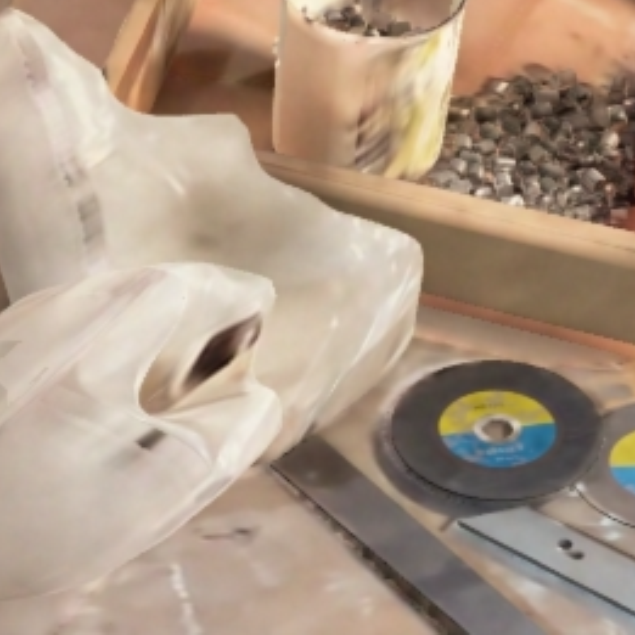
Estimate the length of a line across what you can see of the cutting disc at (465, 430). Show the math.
Actual size ≈ 10.7 cm
Endpoints: (391, 430), (603, 430)
Apparent size = 603 - 391 = 212 px
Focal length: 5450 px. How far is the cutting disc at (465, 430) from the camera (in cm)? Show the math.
Depth = focal length × actual size / apparent size = 5450 × 10.7 / 212 = 275.1 cm
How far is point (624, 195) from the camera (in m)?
2.91
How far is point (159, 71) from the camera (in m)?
2.93
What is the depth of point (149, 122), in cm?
275.8
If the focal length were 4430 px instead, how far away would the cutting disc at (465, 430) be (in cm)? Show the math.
Depth = focal length × actual size / apparent size = 4430 × 10.7 / 212 = 223.6 cm
